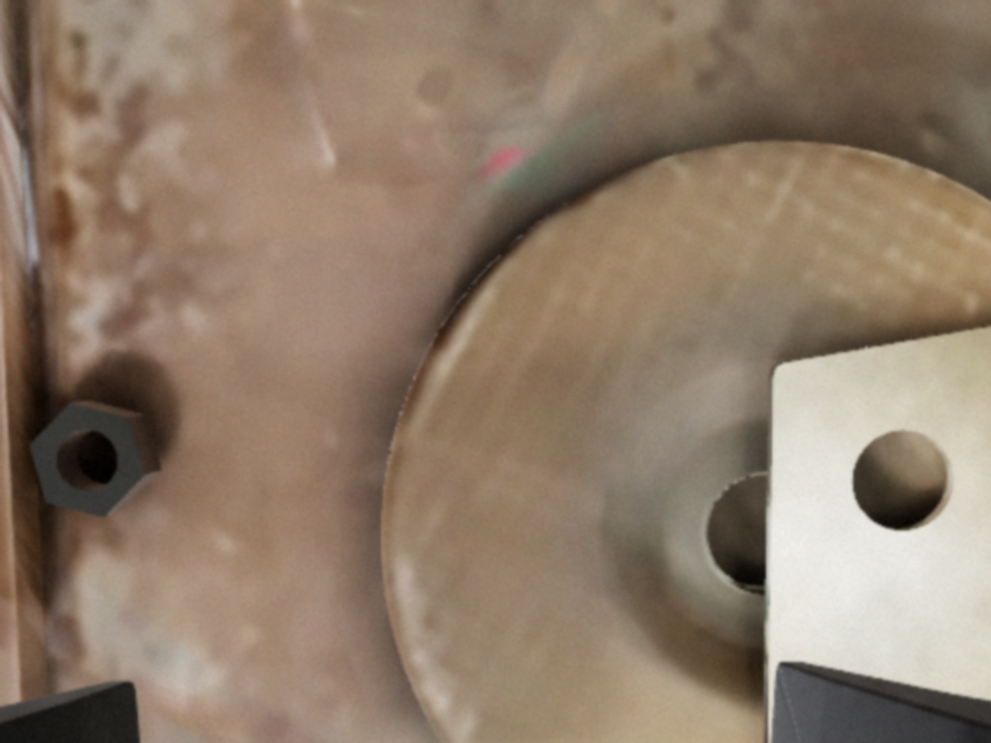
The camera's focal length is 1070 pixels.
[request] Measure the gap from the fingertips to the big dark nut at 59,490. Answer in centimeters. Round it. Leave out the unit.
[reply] 11
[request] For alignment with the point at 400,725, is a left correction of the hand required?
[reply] Yes.
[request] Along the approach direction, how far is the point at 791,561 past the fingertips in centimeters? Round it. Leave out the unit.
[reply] 7
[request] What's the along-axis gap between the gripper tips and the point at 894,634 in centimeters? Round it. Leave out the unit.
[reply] 6
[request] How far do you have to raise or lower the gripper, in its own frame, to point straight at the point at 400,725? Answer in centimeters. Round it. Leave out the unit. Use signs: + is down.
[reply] 4
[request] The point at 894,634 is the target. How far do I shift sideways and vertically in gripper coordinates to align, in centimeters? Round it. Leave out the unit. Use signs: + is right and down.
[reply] [8, 2]
